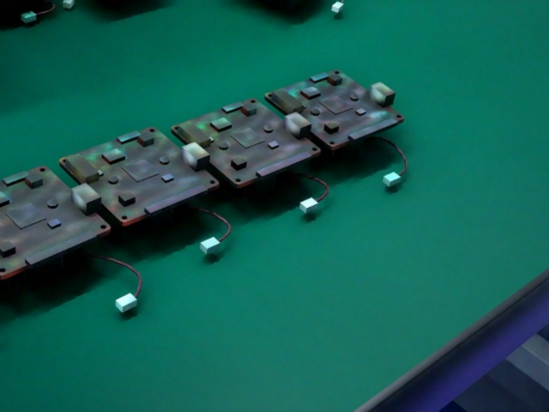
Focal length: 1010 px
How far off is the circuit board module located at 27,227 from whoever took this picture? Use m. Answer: ~0.300 m.
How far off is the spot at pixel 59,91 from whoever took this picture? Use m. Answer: ~0.385 m.
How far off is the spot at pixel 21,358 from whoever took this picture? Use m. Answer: ~0.281 m.
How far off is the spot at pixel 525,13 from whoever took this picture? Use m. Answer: ~0.487 m.
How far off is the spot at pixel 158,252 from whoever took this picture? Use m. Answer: ~0.322 m.
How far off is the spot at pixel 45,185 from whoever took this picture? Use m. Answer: ~0.316 m.
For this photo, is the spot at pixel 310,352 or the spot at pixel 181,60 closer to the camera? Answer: The spot at pixel 310,352.
